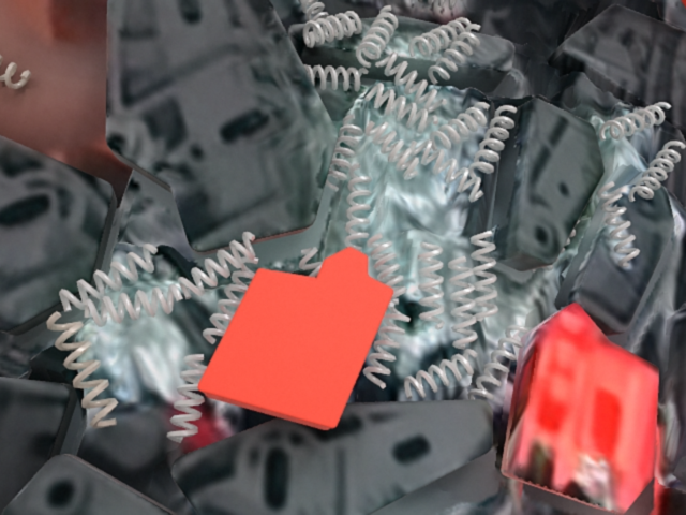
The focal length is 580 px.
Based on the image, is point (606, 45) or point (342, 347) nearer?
point (342, 347)

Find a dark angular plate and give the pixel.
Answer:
(539, 161)

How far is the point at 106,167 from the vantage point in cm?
16.1

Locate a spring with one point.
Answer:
[420,100]

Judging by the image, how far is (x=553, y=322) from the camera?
15.4 cm

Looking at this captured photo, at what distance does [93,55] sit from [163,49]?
4.0cm

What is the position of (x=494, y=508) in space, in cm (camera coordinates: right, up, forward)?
(3.9, -6.5, 14.9)

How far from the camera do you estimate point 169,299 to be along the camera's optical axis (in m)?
0.13

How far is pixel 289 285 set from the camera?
0.421ft

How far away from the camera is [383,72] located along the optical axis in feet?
0.56

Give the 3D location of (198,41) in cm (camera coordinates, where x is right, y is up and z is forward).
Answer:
(-3.5, 5.2, 14.1)

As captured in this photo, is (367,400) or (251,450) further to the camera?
(367,400)

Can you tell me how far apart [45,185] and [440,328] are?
10.3cm

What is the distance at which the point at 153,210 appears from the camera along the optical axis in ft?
0.49

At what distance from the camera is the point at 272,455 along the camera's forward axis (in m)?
0.13

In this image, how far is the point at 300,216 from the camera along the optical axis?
0.14 m

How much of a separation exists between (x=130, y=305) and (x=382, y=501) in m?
0.07

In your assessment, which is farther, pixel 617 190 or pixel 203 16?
pixel 617 190

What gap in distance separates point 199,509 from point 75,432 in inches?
1.56

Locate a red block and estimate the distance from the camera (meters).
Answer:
(281, 372), 0.122 meters
